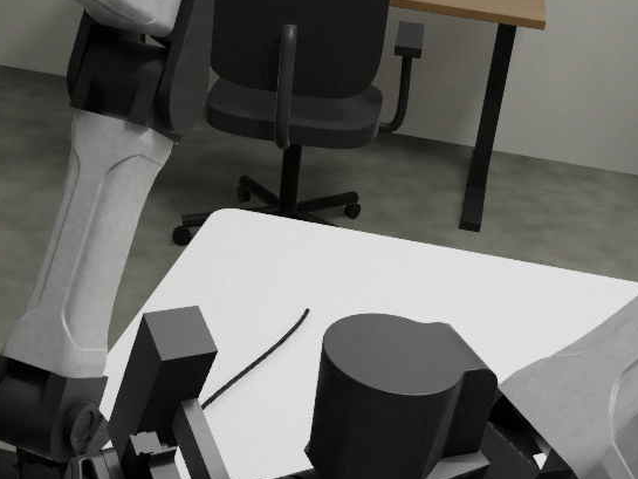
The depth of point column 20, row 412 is 26.6 inches.
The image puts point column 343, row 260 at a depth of 48.2 inches.
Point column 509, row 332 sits 43.6 inches from the camera.
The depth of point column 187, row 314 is 15.5 inches.
